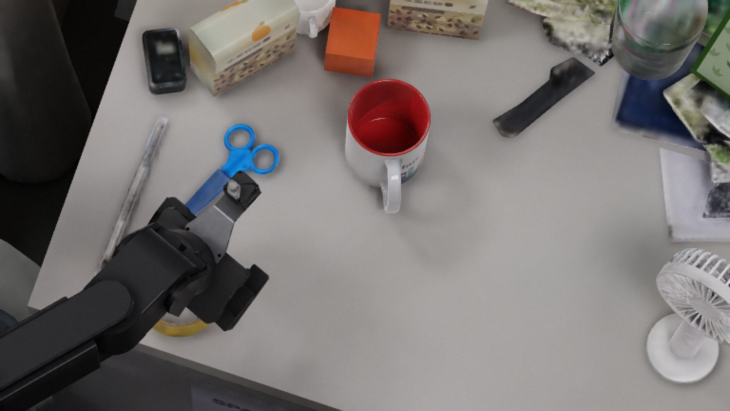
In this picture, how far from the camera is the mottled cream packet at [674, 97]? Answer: Roughly 9.0 feet
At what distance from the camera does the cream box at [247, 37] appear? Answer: Roughly 8.7 feet
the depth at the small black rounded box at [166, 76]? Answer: Roughly 8.9 feet
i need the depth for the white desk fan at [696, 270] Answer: Roughly 8.1 feet
